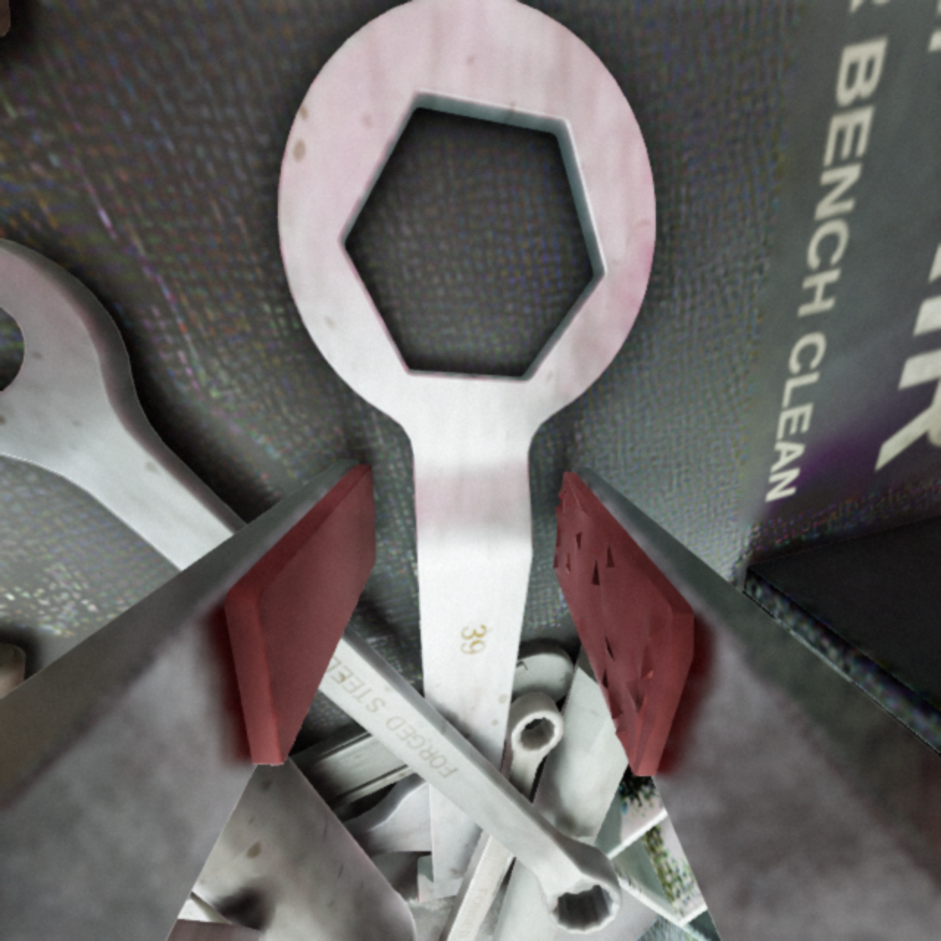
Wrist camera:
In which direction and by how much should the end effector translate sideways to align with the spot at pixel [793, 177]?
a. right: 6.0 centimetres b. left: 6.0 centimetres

a

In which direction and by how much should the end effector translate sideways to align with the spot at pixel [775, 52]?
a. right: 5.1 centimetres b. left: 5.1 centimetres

a

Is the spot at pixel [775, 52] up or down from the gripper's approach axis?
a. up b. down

a

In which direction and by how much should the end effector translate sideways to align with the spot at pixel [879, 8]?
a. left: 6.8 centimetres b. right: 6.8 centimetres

b

